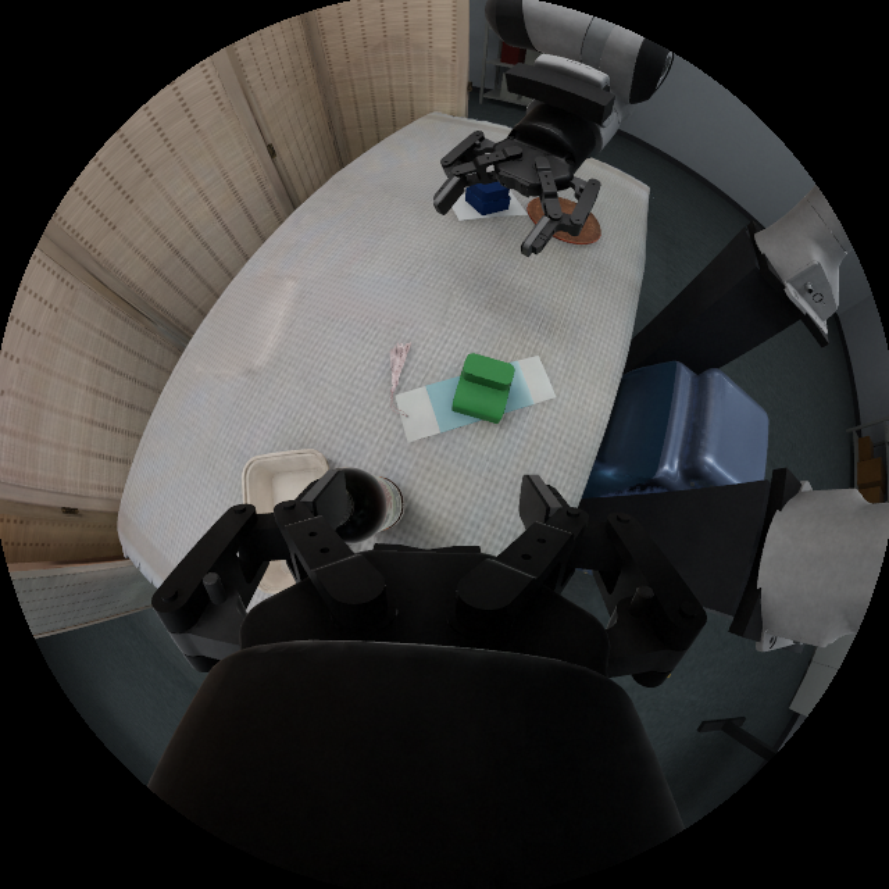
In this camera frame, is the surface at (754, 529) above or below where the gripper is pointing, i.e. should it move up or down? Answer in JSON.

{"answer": "down"}

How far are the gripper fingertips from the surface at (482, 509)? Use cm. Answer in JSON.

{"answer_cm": 24.5}

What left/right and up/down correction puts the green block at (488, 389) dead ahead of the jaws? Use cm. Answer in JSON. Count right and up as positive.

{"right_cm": 6.1, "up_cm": 2.2}

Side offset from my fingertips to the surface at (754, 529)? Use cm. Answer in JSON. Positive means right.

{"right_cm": 30.9}

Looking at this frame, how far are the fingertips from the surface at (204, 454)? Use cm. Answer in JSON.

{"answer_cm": 44.6}

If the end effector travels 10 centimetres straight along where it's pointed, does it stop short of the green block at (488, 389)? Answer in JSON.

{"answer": true}

